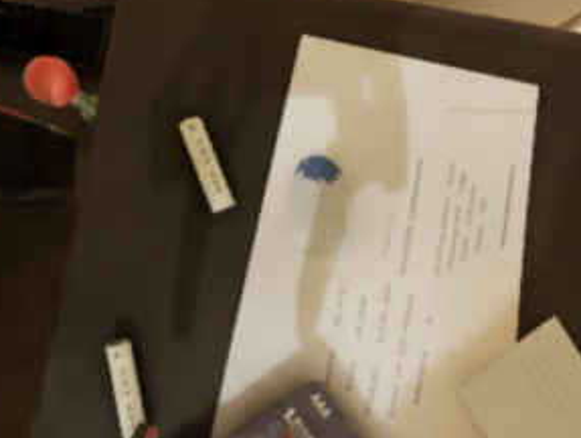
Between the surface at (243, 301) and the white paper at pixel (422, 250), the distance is 8.4 centimetres.
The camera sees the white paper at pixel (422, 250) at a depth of 24.5 centimetres.
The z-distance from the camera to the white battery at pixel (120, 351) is 21.9 centimetres.
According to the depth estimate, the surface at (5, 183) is 27.1 centimetres from the camera.
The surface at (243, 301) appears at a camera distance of 23.4 centimetres.
